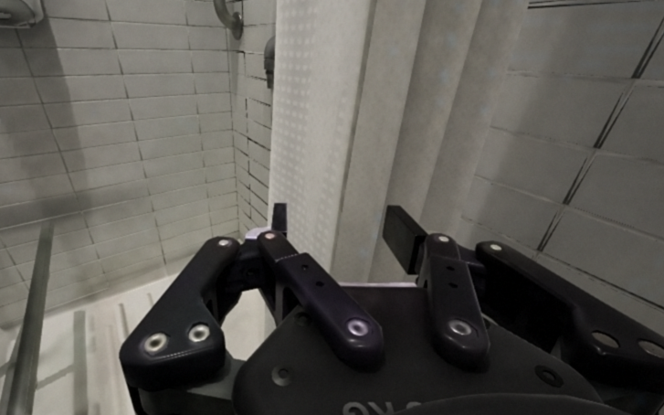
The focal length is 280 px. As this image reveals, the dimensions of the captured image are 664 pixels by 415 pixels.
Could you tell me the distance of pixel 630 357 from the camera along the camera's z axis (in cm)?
8.4

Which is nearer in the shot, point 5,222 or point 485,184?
point 485,184

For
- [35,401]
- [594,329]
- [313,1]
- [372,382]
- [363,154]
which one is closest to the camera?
[372,382]

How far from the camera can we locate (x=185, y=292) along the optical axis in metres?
0.079

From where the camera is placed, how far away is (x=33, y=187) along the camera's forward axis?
0.753 m

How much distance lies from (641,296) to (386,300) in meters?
0.448

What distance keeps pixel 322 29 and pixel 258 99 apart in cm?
80.0

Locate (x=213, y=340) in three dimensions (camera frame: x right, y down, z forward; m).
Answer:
(-0.030, 0.032, 0.067)

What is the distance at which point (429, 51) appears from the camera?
257mm

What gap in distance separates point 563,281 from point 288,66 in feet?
0.716

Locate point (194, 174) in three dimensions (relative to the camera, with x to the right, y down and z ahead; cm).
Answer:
(-59.2, -14.3, 109.7)

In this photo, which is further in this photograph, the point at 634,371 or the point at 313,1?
the point at 313,1

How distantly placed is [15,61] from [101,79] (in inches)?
7.85

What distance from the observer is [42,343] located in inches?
34.28

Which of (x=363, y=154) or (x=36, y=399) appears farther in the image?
(x=36, y=399)

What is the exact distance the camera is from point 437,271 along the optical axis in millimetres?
100

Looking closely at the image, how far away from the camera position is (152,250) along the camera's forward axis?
111.5 cm

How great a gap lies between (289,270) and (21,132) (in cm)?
111.2

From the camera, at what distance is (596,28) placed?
0.349m

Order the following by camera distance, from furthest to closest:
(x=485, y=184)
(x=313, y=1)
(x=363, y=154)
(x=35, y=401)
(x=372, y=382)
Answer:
(x=35, y=401), (x=485, y=184), (x=363, y=154), (x=313, y=1), (x=372, y=382)

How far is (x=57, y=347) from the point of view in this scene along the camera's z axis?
0.871 m

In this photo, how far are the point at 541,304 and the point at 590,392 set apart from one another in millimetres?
37

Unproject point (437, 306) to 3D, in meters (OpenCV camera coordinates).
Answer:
(0.027, 0.026, 0.084)
